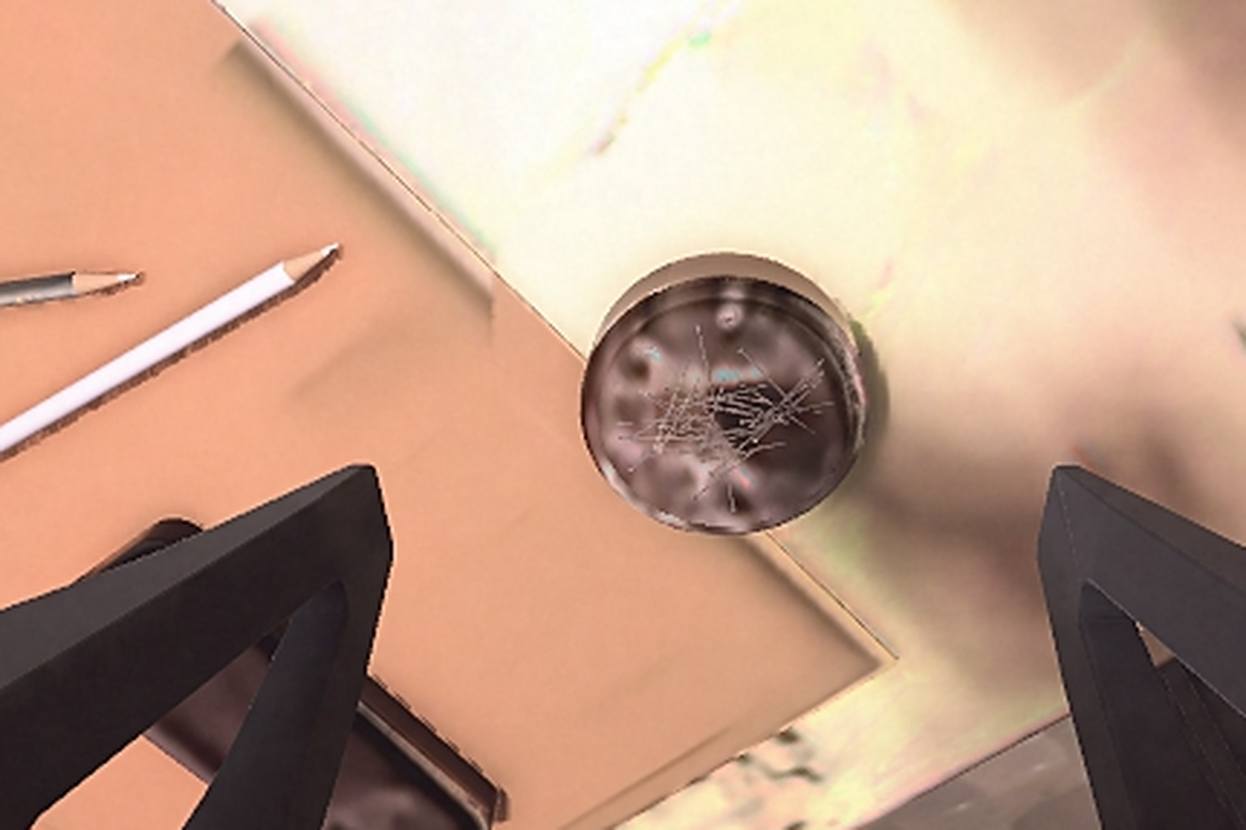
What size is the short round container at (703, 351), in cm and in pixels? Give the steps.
Physical span ≈ 8.2 cm
Opposite edges: (581, 393), (869, 393)
Apparent span = 869 - 581 = 288 px
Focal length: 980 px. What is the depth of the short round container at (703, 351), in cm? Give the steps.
Distance from the camera = focal length · physical span / apparent span = 980 · 8.2 / 288 = 27.9 cm
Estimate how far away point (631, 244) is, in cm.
28.7
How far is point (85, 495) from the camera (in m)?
0.325
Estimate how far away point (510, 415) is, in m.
0.310
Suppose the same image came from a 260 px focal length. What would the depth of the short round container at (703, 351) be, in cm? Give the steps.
Distance from the camera = focal length · physical span / apparent span = 260 · 8.2 / 288 = 7.4 cm
